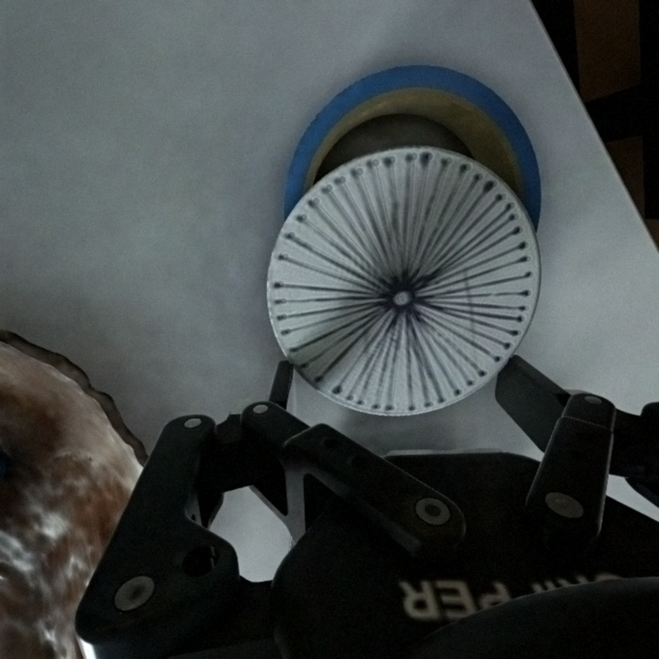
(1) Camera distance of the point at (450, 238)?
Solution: Around 132 mm
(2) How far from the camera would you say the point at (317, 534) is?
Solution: Around 71 mm
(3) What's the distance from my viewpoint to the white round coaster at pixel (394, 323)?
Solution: Around 142 mm
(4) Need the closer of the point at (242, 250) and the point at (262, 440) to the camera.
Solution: The point at (262, 440)
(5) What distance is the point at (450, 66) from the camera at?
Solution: Around 145 mm
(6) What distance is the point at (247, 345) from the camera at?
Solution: Around 180 mm
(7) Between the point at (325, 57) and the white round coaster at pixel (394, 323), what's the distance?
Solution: Around 106 mm
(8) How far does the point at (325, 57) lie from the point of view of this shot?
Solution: Around 143 mm
